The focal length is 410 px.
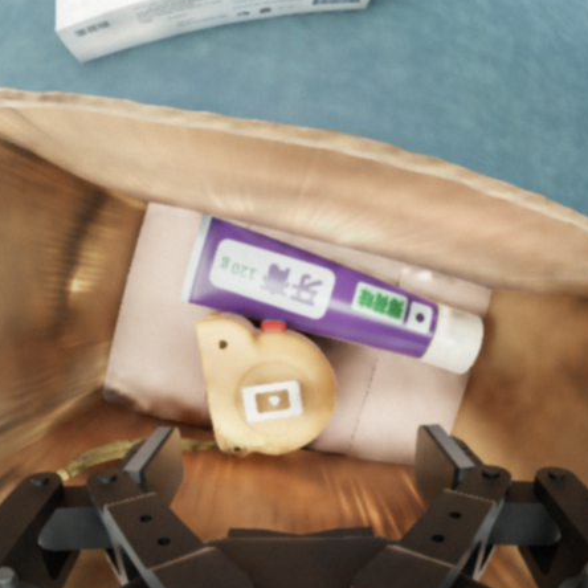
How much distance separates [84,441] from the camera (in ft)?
0.559

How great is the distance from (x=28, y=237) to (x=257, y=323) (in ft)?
0.442

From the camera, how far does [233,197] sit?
0.450ft

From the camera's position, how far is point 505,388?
0.197 m

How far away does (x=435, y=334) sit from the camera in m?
0.201

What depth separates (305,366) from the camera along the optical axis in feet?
0.645

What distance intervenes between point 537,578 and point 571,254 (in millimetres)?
92

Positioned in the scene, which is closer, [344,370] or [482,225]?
[482,225]

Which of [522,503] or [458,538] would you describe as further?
[522,503]

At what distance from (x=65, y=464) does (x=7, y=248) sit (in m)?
0.094

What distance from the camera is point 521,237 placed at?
0.358ft

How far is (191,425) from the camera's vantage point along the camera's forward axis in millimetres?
233

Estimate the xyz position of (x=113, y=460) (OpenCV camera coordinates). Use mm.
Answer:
(-82, 74, 163)

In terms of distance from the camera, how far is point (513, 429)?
0.584 ft

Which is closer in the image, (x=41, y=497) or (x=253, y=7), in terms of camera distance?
(x=41, y=497)

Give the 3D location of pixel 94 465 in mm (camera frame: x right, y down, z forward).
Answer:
(-87, 74, 154)
